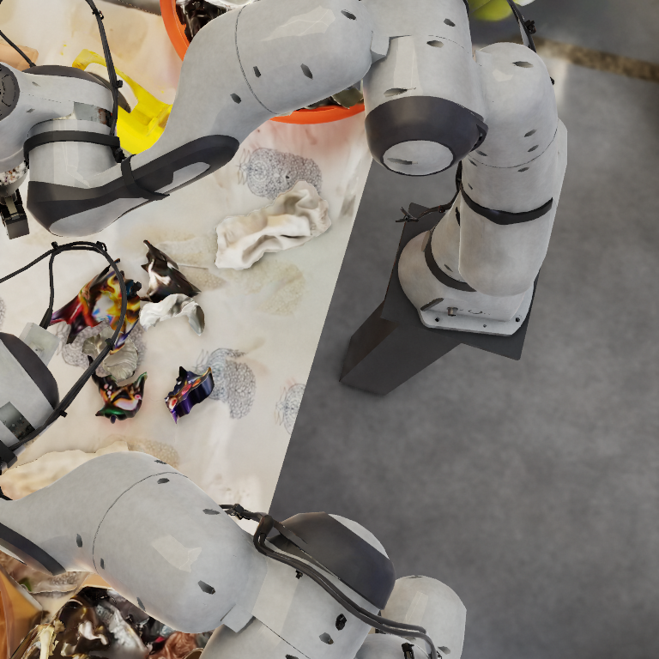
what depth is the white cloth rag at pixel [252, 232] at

~1.50 metres.

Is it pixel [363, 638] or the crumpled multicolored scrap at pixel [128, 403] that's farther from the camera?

The crumpled multicolored scrap at pixel [128, 403].

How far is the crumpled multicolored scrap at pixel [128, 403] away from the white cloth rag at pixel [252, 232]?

~0.32 metres.

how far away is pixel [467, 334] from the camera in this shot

~1.55 metres.

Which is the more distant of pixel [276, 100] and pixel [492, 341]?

Pixel [492, 341].

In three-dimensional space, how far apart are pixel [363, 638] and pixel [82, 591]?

~0.58 metres.

